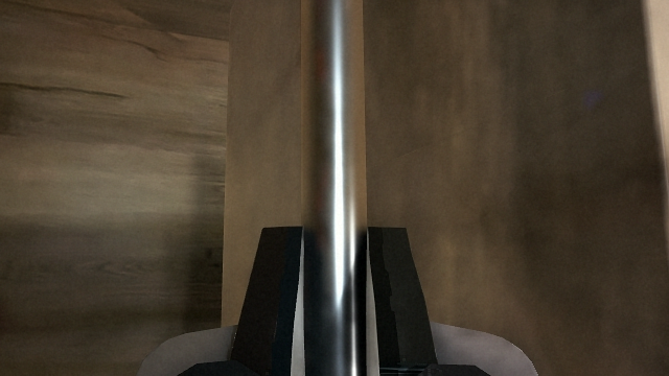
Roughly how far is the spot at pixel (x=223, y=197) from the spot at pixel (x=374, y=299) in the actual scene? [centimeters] 68
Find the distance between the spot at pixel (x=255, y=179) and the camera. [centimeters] 27
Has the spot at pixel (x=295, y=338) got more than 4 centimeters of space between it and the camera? Yep
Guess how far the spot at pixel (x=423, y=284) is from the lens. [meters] 0.12
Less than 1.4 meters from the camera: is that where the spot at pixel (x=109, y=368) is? Yep
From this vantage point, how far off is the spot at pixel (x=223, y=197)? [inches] 29
